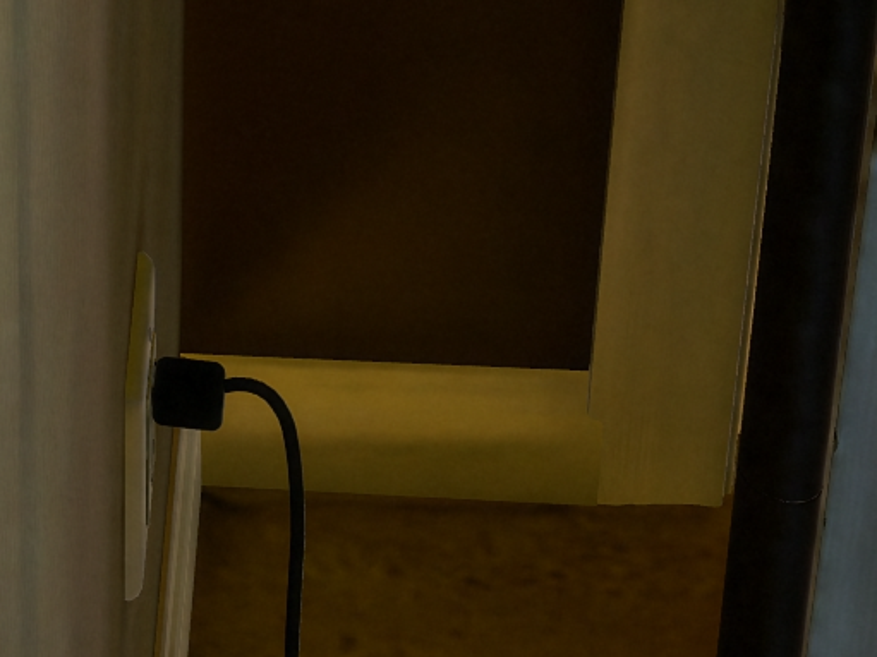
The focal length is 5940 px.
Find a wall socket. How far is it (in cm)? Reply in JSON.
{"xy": [134, 489], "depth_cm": 205.0}
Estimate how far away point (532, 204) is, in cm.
241.4
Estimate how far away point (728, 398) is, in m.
2.48
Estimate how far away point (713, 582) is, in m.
2.50
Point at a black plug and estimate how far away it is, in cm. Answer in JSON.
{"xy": [199, 381], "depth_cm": 205.2}
